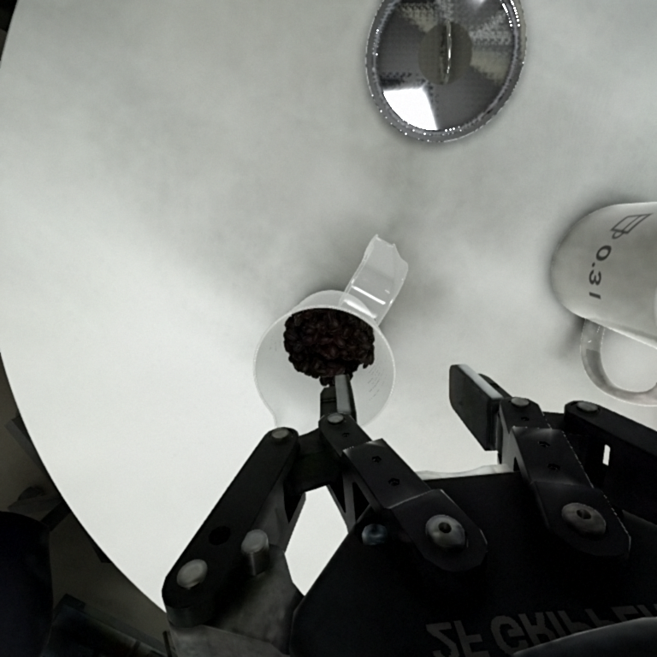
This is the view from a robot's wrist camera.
The beans at pixel column 310, row 363 on the left side of the tool? Yes or no? Answer: Yes
How far is the white mug at pixel column 609, row 240 from the fingertips, broken down into sideways, up-down and forward-back? Answer: The displacement from the fingertips to the white mug at pixel column 609, row 240 in the end-effector frame is 132 mm right, 66 mm up and 54 mm forward.
Quick sanity check: is the point at column 2, row 76 closer than 160 mm to the end effector tips? Yes or no? Answer: No
Looking at this photo, what's the depth of the beans at pixel column 310, row 363? Answer: The beans at pixel column 310, row 363 lie at roughly 257 mm from the camera.
How much lateral travel brings the tool tip in line with the point at column 146, row 506? Answer: The side-to-side move that centers the gripper on the point at column 146, row 506 is 213 mm left.
Would the gripper still be short of the point at column 11, row 233 after advancing 110 mm in the direction it points? Yes or no? Answer: Yes
how far in front of the tool tip is the point at column 146, row 506, along the approach Answer: Counting only the direction the gripper points, the point at column 146, row 506 is ahead of the jaw tips by 144 mm.
